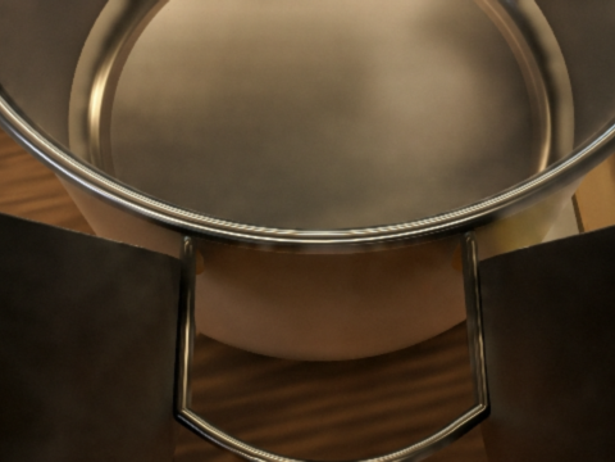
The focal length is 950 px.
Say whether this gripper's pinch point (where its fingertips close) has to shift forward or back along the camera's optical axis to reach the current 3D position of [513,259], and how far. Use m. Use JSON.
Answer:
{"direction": "back", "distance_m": 0.027}

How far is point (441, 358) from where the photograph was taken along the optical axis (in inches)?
6.19

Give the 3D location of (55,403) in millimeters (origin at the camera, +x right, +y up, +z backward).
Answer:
(-17, -11, -63)

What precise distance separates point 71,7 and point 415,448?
10.3cm

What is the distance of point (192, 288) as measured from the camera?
0.10 metres

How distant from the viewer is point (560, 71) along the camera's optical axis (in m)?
0.17

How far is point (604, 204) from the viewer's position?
2.240 feet

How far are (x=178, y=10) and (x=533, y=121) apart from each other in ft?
0.23

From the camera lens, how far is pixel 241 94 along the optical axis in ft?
0.57

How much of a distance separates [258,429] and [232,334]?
0.058ft

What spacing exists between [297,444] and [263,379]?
0.01 metres

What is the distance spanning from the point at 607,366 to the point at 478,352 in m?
0.04

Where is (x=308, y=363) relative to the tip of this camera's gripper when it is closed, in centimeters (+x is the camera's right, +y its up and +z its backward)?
(-0.2, -1.4, -4.5)

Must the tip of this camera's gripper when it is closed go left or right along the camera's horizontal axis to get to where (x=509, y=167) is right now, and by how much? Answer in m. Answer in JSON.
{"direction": "right", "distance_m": 0.034}

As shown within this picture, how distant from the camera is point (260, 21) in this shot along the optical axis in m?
0.18

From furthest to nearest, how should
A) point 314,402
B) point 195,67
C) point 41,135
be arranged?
point 195,67
point 314,402
point 41,135

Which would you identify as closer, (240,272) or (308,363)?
(240,272)

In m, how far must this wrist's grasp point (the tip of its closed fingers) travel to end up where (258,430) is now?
0.05

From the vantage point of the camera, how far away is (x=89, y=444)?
71 mm

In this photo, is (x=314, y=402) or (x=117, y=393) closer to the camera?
(x=117, y=393)

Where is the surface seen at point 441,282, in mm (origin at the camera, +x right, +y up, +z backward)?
(17, -7, -123)

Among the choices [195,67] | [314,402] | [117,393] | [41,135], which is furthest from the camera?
[195,67]

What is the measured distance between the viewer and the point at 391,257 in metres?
0.11

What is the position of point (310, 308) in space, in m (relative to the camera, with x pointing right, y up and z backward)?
(0.000, -0.010, -0.125)

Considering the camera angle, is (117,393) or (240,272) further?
(240,272)

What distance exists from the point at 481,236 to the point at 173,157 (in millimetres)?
75

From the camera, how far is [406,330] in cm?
14.4
